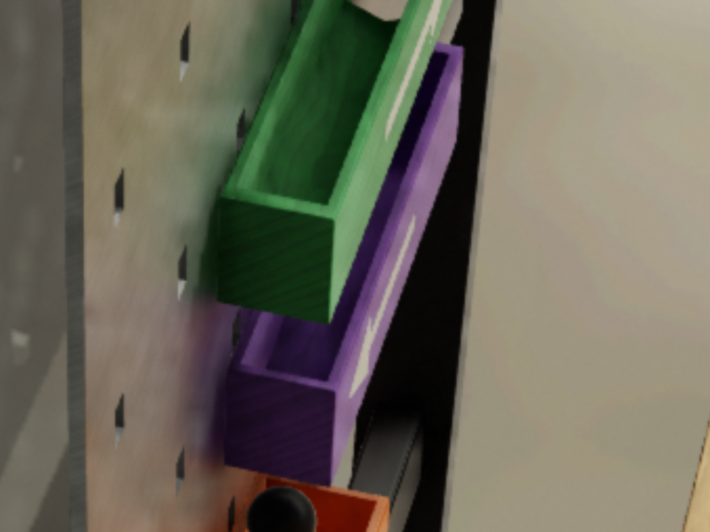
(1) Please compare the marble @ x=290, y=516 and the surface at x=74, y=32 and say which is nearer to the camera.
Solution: The surface at x=74, y=32
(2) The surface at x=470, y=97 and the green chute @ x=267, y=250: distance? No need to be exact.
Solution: 25 inches
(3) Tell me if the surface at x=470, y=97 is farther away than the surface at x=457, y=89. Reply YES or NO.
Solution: YES
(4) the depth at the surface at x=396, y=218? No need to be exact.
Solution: 41 inches
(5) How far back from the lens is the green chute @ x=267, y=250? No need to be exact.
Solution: 38 inches
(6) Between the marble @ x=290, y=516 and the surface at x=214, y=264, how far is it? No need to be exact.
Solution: 4 inches
